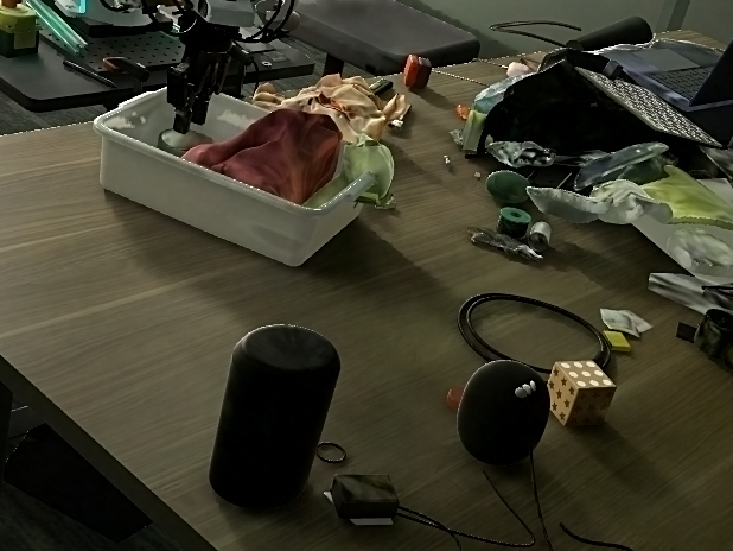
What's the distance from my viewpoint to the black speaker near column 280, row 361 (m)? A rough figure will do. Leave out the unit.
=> 1.1
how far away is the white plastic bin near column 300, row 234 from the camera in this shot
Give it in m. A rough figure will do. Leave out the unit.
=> 1.6
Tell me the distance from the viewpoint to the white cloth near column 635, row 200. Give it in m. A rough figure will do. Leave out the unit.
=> 1.9
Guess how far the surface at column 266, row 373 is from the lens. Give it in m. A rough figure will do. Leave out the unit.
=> 1.1
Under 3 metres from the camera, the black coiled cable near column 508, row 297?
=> yes
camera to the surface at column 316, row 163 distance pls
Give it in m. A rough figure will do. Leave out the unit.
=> 1.8
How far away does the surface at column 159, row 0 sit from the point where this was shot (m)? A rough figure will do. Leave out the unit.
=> 1.6
